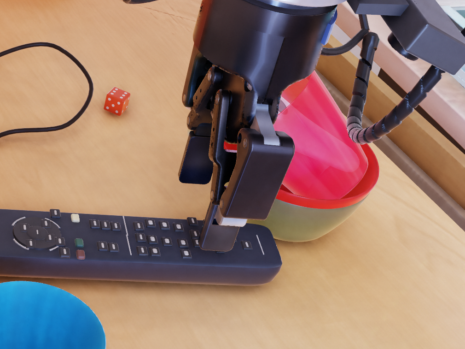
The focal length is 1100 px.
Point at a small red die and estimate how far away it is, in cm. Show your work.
Position in the image: (117, 106)
Edges: (112, 112), (121, 89)
Size in the image = √((121 - 112)² + (112 - 89)²) = 25 px
Actual size ≈ 2.0 cm
Distance = focal length · actual size / size in the image = 1100 · 2.0 / 25 = 88.0 cm
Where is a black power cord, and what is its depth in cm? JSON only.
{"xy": [62, 126], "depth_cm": 81.6}
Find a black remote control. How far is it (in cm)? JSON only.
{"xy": [8, 249], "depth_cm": 67.6}
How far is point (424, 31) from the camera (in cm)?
59.1
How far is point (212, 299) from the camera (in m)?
0.72
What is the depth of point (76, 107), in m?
0.87
